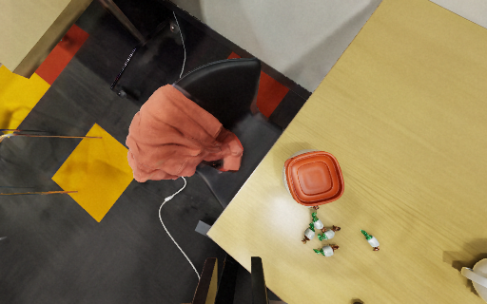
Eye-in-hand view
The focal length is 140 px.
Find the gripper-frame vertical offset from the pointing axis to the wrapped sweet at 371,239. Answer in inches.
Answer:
down: 5.3
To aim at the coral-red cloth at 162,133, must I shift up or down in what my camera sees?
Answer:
up
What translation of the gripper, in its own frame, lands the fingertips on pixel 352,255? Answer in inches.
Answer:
right: 11.1 / down: 7.2 / forward: 10.3
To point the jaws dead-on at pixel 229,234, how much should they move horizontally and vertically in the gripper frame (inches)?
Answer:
left: 1.3 / down: 5.7
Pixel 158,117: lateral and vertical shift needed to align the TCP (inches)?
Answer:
left: 7.4 / up: 6.3
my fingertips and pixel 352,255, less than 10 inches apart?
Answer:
nope
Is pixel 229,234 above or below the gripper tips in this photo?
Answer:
above
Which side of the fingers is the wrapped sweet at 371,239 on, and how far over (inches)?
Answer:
right: 12.5
